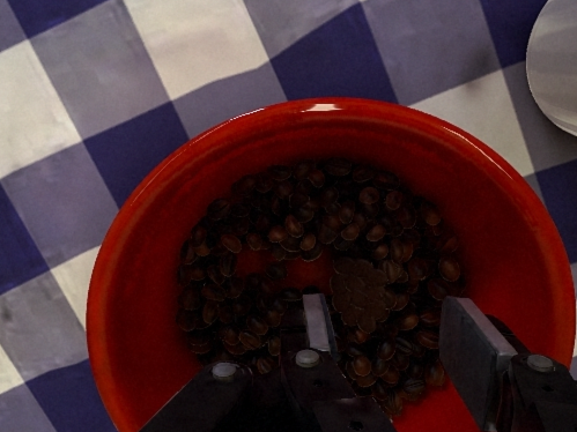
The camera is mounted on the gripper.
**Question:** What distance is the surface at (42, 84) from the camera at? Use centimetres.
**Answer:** About 21.2 cm.

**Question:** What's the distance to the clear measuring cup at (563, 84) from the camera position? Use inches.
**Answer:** I'd say 6.9 in.

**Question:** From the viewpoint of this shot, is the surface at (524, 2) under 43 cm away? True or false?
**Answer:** true

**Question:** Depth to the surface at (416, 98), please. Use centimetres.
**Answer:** It's about 21.5 cm away.

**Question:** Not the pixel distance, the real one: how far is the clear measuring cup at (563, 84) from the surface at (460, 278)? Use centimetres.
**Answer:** I get 8.1 cm.

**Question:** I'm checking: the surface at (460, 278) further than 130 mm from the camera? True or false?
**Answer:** true

